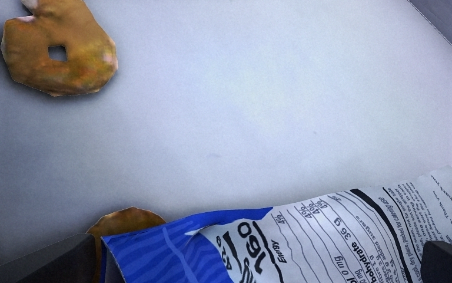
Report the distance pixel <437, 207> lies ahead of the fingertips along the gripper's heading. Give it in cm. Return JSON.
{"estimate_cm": 5.2}

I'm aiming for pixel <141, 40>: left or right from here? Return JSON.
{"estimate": "left"}

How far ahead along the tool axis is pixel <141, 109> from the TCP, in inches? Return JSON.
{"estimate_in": 1.9}

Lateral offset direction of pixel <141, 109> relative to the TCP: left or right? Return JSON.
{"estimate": "left"}

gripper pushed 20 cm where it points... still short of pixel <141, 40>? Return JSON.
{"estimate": false}

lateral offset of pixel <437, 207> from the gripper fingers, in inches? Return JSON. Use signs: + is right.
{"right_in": 2.8}

